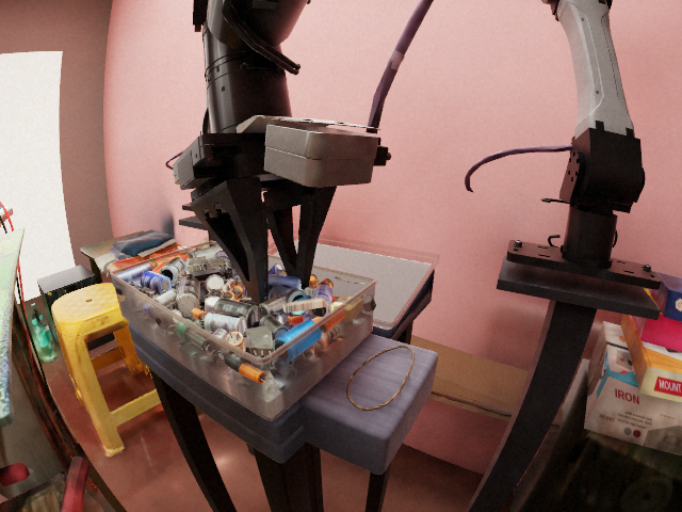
1. Depth of the yellow plastic stool at (x=79, y=317) from the viewer in inches? Spell it out.
twenty-nine inches
2. how far is the yellow plastic stool at (x=79, y=317) from the dark blue bag at (x=122, y=246) in real life
Report lengths in inches. Spell it out.
twenty-six inches
3. Say the depth of the spot at pixel (x=602, y=26). Report lengths in inches. Spell it out.
nine inches
4. Which object lies further away from the lens, the dark blue bag at (x=122, y=246) or the spot at pixel (x=223, y=194)?
the dark blue bag at (x=122, y=246)
5. If you measured straight from the spot at pixel (x=162, y=242) to the spot at pixel (x=654, y=447) with a ruler, what would you get in inches? Spell it out.
sixty-nine inches
